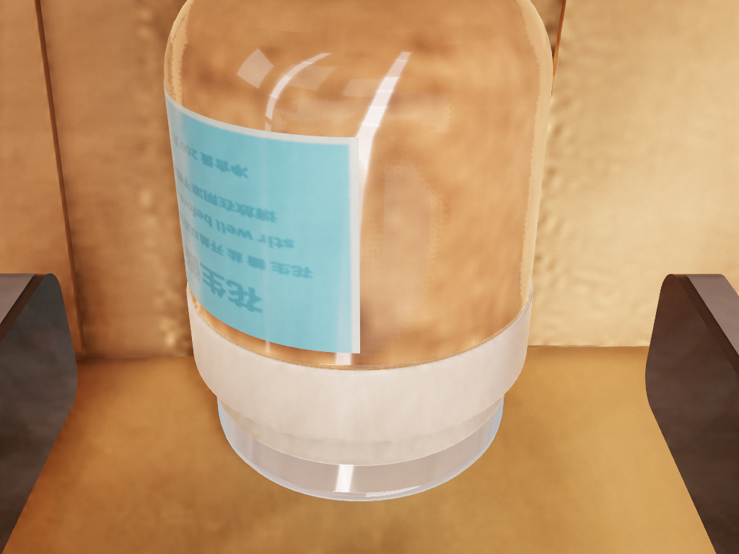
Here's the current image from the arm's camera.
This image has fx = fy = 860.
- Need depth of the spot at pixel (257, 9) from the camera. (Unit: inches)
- 5.3 in
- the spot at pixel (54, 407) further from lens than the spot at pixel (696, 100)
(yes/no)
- no
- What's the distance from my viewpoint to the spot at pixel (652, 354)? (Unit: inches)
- 4.9 in
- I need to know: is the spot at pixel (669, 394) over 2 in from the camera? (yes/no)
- yes
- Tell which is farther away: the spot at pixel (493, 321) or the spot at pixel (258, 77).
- the spot at pixel (493, 321)
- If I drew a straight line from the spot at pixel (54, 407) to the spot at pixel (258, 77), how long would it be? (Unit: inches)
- 2.2 in
